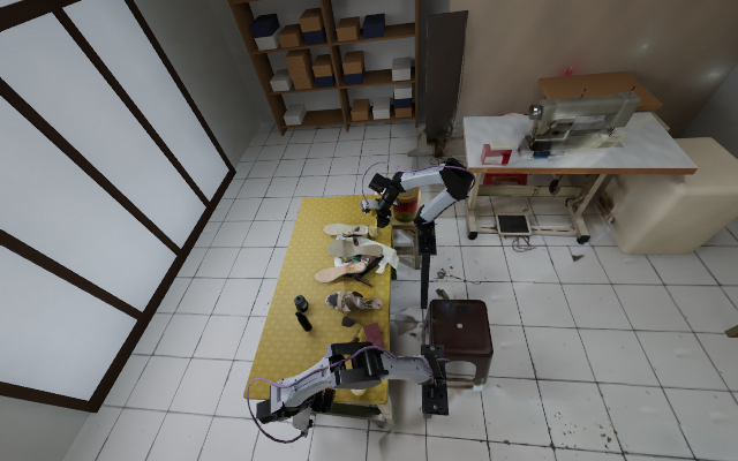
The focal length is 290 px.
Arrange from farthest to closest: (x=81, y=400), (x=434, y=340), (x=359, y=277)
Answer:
(x=81, y=400)
(x=434, y=340)
(x=359, y=277)

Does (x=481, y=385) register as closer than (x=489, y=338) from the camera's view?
No

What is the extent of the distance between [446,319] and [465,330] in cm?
9.3

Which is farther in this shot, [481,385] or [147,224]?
[147,224]

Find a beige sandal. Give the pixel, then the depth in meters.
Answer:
(349,301), 1.108 meters

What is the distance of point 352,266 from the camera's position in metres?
1.250

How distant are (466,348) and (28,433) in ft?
7.303

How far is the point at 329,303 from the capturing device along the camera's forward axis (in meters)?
1.193

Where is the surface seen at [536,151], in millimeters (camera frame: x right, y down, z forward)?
(967, -455, 1679)

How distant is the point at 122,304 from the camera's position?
1.920 meters

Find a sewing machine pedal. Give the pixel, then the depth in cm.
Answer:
(520,223), 218.1 cm

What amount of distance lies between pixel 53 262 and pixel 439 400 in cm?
204.3

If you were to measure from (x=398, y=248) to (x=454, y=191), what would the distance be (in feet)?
3.878

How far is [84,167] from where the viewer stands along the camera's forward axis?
5.598 feet

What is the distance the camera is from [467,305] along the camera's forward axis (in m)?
1.427

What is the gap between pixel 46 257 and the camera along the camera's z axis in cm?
152.5

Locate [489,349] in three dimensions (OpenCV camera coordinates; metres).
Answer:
(0.532, 0.527, 1.286)

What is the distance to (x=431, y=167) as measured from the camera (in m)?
1.056

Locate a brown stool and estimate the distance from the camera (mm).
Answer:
(439, 320), 1397 mm

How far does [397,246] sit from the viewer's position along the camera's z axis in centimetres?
217.4
